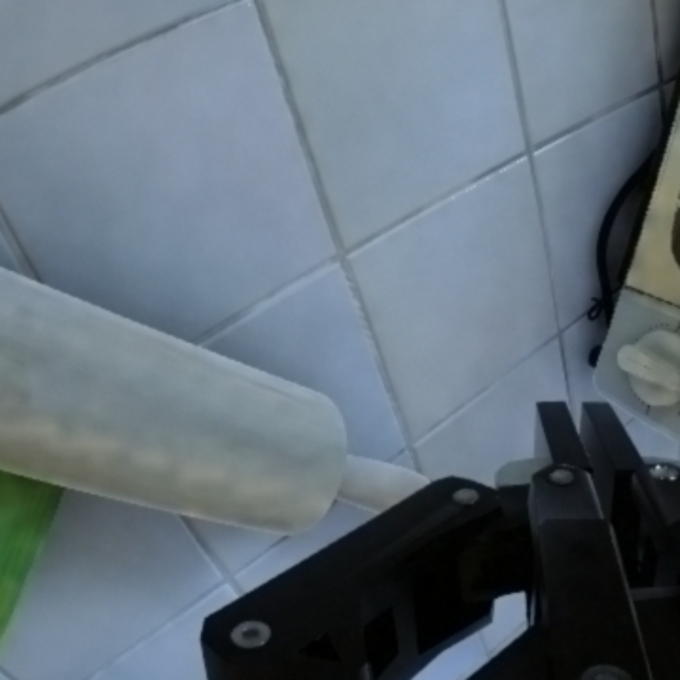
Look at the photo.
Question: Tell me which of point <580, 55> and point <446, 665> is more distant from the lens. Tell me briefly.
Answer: It would be point <446, 665>.

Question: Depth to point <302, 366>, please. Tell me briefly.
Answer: 29.9 cm from the camera.

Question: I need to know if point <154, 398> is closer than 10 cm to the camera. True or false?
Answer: false

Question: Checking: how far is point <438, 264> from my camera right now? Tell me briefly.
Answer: It's roughly 31.8 cm from the lens.

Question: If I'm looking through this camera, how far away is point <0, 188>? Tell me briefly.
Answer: About 21.1 cm from the camera.

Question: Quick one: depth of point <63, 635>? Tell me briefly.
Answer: About 27.8 cm.

